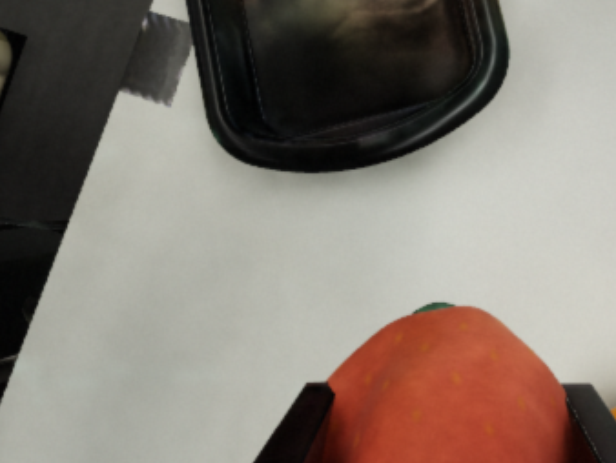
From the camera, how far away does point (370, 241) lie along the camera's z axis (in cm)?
23.4

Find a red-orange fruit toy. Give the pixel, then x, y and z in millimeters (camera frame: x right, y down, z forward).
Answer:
[423,442], at (18, 29, 63)

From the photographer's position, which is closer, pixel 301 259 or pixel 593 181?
pixel 593 181

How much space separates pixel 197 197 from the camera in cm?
27.3

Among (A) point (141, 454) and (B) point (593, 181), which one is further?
(A) point (141, 454)

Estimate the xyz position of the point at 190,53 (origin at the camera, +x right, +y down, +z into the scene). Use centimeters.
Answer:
(-6.0, -10.6, 26.9)

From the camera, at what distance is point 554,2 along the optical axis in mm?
180

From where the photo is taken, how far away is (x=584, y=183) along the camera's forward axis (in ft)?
0.603

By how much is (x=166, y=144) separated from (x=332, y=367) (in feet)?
0.514

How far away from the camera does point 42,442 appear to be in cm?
32.3

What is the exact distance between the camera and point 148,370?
0.293 metres

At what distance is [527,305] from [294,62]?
0.182 m

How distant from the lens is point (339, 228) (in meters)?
0.240

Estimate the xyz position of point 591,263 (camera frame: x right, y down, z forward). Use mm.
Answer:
(143, 18, 187)

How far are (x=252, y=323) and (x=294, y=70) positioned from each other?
5.56 inches

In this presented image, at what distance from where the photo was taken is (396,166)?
0.224 meters

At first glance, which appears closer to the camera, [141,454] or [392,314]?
[392,314]

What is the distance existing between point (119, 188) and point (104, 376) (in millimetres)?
105
